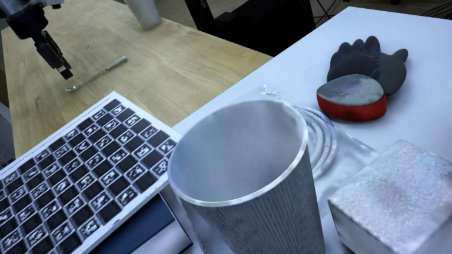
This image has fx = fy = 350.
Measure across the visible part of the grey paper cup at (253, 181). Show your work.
True size ~ 8.7 cm
Endpoints: (176, 193), (312, 173)
Apparent size = sqrt((312 - 176)**2 + (193 - 173)**2) = 137 px
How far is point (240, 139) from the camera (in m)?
0.285
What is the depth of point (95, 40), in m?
1.187
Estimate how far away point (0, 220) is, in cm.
34.8
